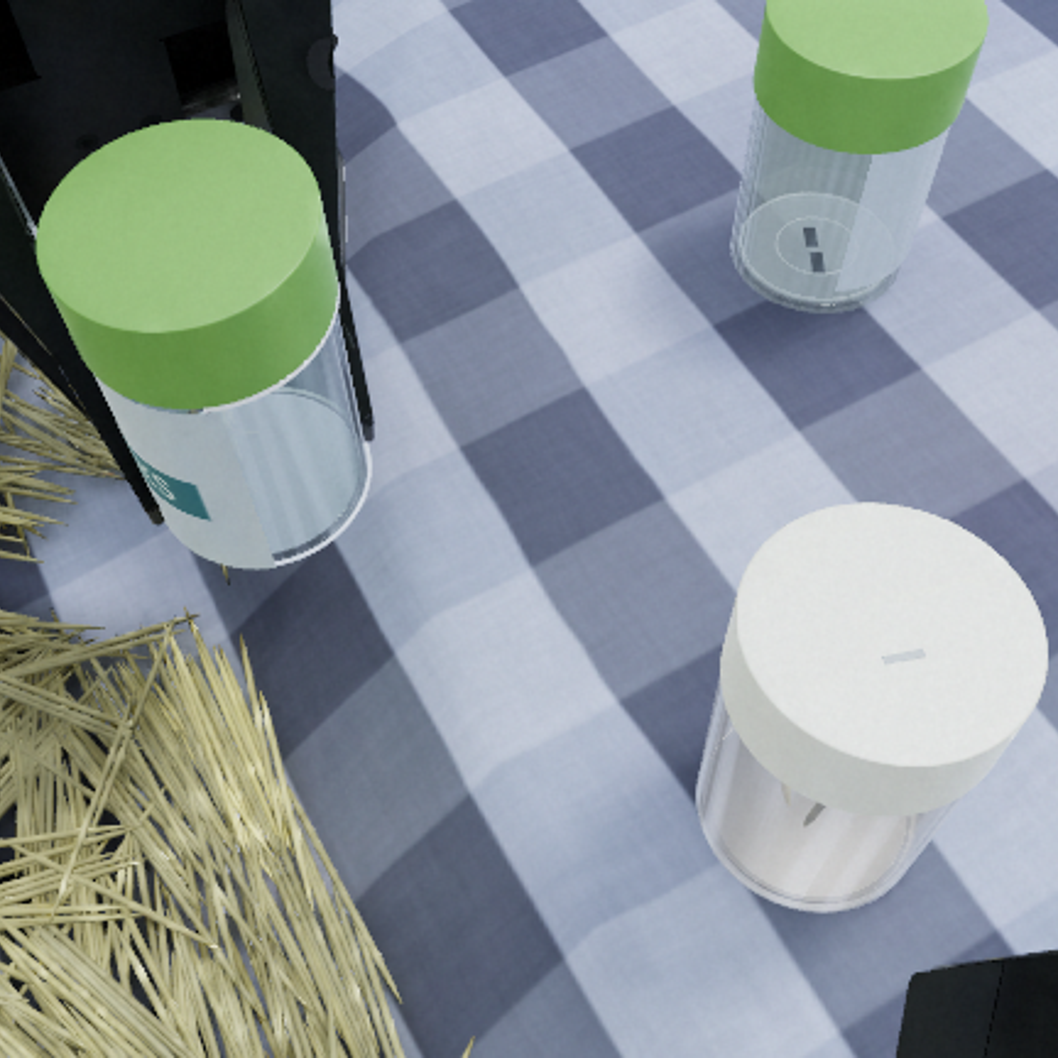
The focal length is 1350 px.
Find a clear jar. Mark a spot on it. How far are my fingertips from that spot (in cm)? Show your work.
Where the fingertips would meet: at (389, 951), depth ≈ 11.3 cm
Clear jar: at (838, 870), depth ≈ 25.1 cm
Ahead = object depth − fingertip depth = 25.1 − 11.3 = 13.8 cm
Right of the fingertips ≈ 8.0 cm
Down from the fingertips ≈ 2.8 cm
Straight-line distance = √(ahead² + right² + down²) = √(13.8² + 8.0² + 2.8²) = 16.2 cm
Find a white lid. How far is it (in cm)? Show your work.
Pixel: (936, 652)
Opposite edges: (744, 569), (1008, 745)
Span in the image = √((1008 − 744)² + (745 − 569)²) = 317 px
Actual span ≈ 4.9 cm
Depth = focal length × actual span ÷ span in the image = 1350 × 4.9 ÷ 317 = 20.9 cm
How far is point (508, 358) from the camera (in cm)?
36.2
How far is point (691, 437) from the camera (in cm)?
34.4
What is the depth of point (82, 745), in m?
0.330
